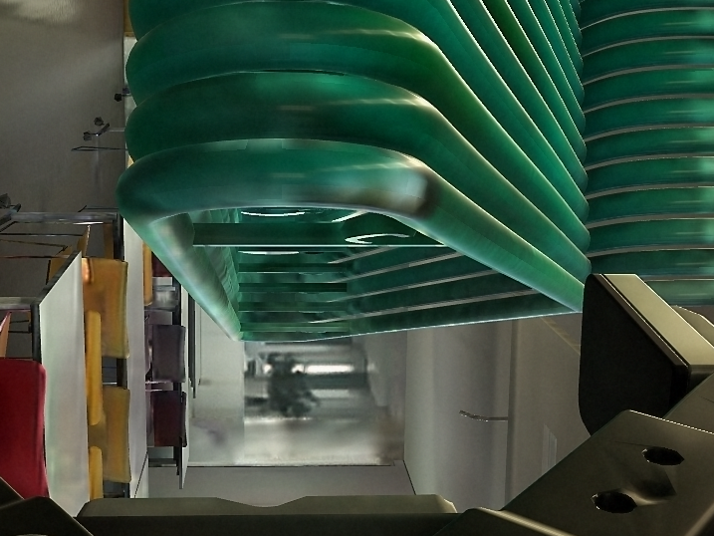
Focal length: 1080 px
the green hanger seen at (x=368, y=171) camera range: 13.9 cm.
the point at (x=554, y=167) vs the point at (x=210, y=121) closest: The point at (x=210, y=121).
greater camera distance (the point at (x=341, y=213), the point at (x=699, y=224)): The point at (x=341, y=213).
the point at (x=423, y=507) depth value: 8.8 cm.
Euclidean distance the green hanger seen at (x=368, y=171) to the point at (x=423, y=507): 6.1 cm.
